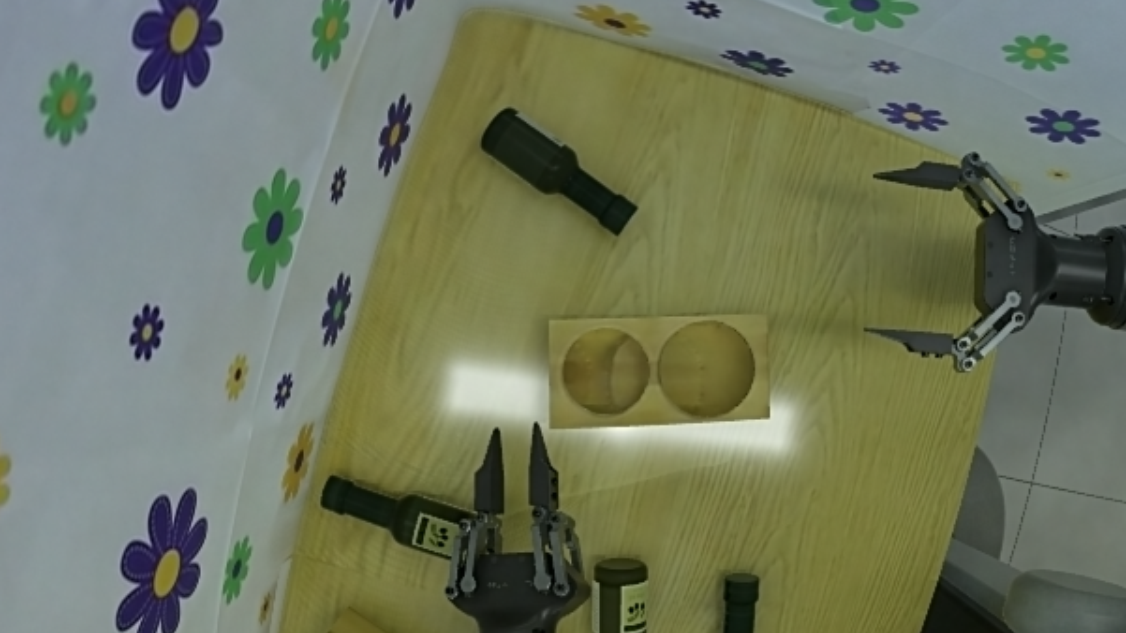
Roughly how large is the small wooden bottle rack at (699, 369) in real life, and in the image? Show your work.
Physical size ≈ 17.7 cm
Edge pixels: (549, 374), (767, 368)
Size in the image = sqrt((767 - 549)^2 + (374 - 368)^2) = 218 px
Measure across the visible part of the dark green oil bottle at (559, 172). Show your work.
Physical size ≈ 14.5 cm
Edge pixels: (489, 122), (629, 222)
Size in the image = sqrt((629 - 489)^2 + (222 - 122)^2) = 172 px
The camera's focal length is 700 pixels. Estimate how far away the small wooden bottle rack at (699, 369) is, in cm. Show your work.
Distance from the camera = focal length * physical size / size in the image = 700 * 17.7 / 218 = 56.8 cm
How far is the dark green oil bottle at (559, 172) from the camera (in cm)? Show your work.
Distance from the camera = focal length * physical size / size in the image = 700 * 14.5 / 172 = 59.0 cm
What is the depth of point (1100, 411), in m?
1.39
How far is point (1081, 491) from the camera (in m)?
1.36
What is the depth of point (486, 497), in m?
0.44
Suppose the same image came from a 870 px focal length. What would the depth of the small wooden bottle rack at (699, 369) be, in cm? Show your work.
Distance from the camera = focal length * physical size / size in the image = 870 * 17.7 / 218 = 70.6 cm
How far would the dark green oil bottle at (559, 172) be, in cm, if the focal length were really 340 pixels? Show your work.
Distance from the camera = focal length * physical size / size in the image = 340 * 14.5 / 172 = 28.7 cm
